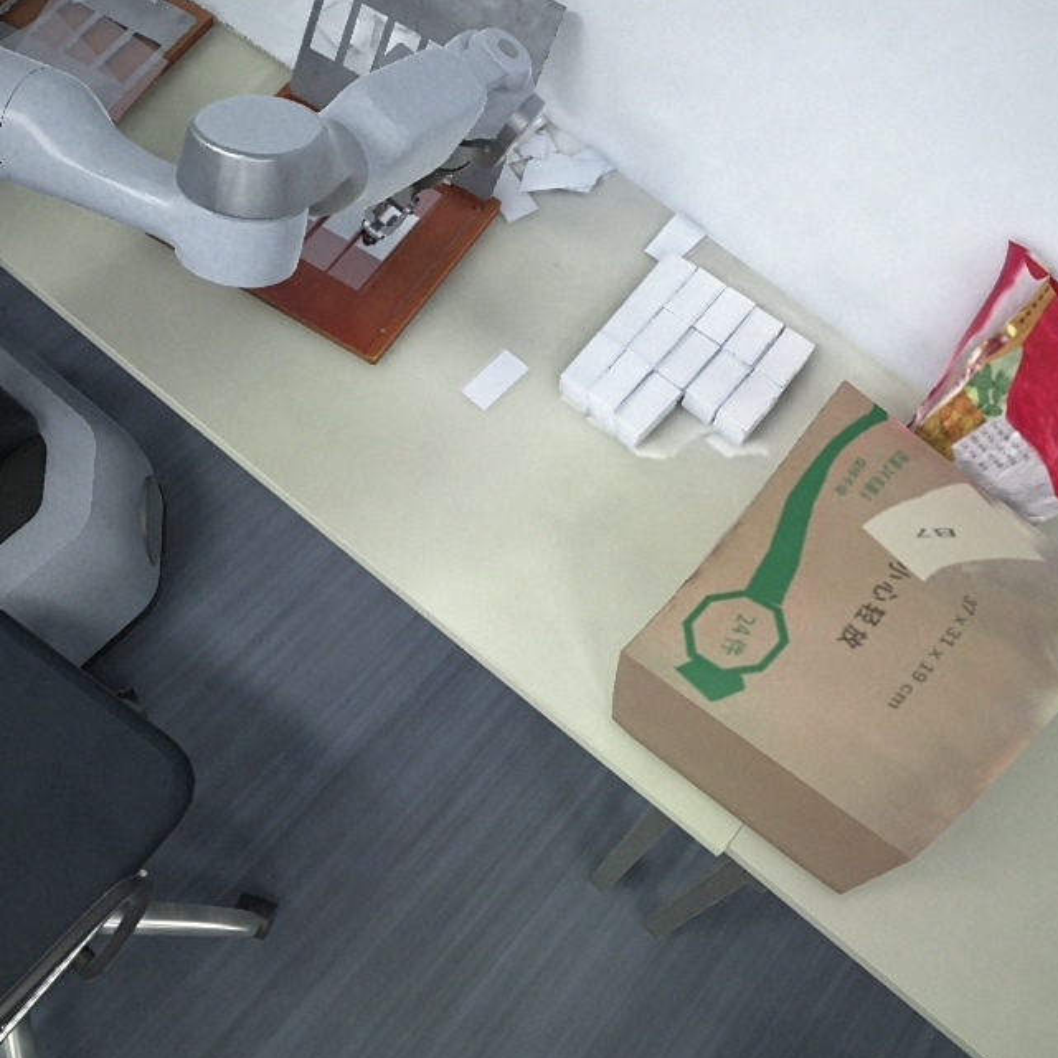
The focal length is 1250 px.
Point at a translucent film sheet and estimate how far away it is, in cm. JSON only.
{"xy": [96, 56], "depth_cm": 148.4}
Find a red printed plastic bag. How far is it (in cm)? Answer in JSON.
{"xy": [1014, 383], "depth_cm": 130.6}
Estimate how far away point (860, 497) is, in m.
1.178
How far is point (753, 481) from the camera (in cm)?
140.9
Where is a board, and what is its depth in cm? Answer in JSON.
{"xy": [167, 27], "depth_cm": 152.5}
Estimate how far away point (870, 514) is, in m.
1.167
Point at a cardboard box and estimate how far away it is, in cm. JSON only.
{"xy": [793, 652], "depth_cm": 109.0}
